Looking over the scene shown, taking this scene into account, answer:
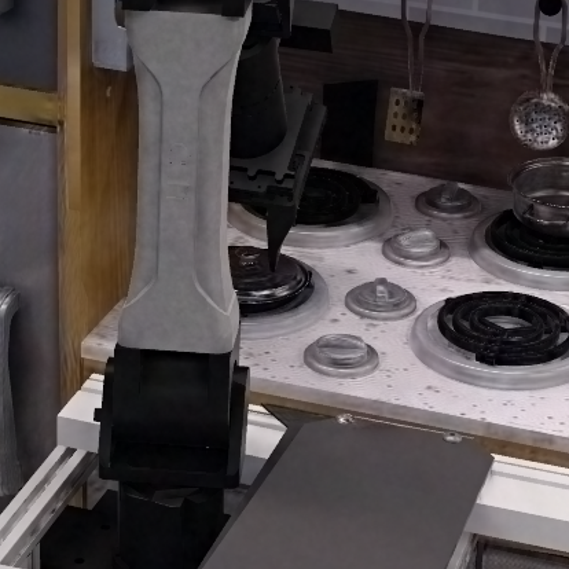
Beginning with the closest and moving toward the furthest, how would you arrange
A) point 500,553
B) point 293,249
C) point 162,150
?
point 162,150, point 500,553, point 293,249

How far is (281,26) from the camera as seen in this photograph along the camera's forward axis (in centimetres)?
151.0

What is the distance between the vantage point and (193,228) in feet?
4.151

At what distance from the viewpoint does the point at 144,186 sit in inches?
49.71

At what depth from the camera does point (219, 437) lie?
1.305 m

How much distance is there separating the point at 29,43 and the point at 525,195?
1.401ft

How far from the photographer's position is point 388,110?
1.843 m

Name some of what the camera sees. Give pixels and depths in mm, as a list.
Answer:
- stove knob (337, 355): 1593 mm
- hanging slotted turner (402, 138): 1841 mm
- silver hanging skimmer (560, 136): 1790 mm
- silver metal pot (565, 195): 1830 mm

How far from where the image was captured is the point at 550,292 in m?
1.720

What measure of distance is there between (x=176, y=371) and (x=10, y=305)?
34.0 cm

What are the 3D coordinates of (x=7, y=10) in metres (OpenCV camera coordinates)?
(-0.183, -0.182, 1.520)

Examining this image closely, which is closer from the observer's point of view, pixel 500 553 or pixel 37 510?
pixel 37 510

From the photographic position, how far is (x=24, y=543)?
4.293 ft

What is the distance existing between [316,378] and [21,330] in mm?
220

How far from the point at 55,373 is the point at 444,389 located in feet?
0.929

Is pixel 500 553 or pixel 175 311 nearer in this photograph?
pixel 175 311

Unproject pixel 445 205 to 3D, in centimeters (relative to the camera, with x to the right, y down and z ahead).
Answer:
(13.0, -6.3, 183.3)

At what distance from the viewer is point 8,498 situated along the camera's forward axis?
5.588 feet
